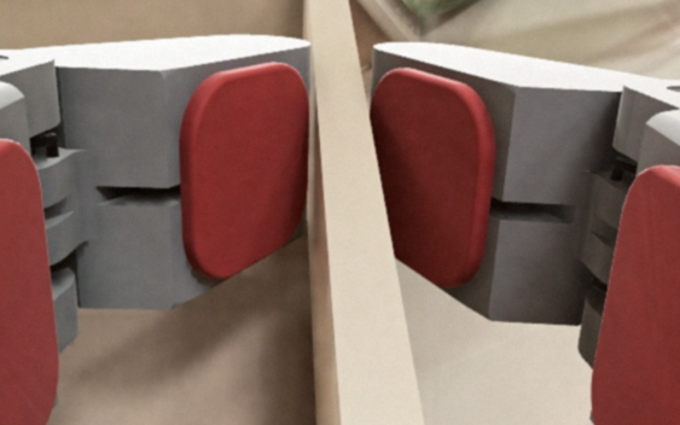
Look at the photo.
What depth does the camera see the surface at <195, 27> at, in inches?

8

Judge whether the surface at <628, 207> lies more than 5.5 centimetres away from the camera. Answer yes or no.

Yes.

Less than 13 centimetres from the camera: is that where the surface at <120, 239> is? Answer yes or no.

Yes.

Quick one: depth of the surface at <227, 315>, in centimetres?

14

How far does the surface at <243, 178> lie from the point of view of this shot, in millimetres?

112

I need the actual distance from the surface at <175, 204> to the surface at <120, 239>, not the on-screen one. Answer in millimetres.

9

